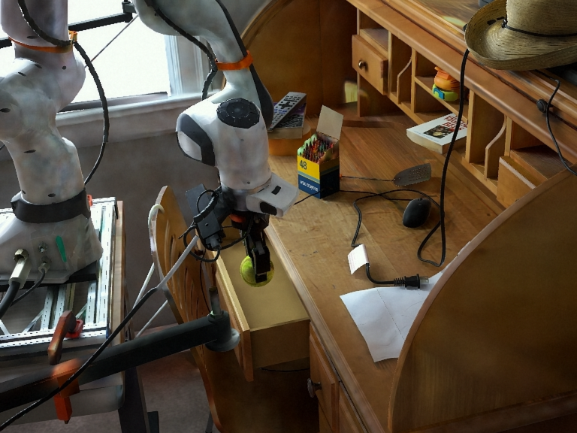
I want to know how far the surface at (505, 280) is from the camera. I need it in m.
1.16
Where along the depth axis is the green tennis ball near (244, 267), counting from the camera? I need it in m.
1.58
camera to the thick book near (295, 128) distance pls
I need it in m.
2.05
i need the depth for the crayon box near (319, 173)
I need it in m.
1.85
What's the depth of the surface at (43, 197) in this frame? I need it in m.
1.52
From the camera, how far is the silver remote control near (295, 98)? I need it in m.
2.15
